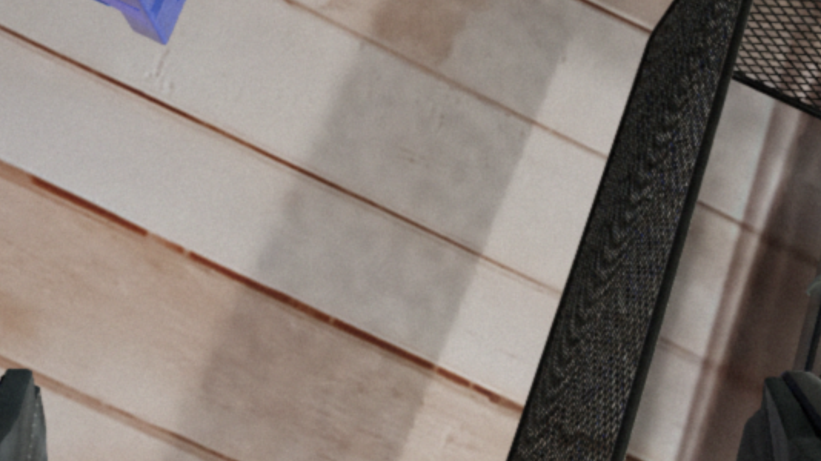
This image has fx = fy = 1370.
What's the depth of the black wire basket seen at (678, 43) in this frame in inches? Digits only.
18.5
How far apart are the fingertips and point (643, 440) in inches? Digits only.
15.9
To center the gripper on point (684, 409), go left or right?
right
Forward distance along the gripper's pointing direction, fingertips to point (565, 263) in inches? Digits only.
13.3
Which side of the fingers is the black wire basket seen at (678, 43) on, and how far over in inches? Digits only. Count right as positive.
+3.7
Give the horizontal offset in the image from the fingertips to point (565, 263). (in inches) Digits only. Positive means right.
+2.4
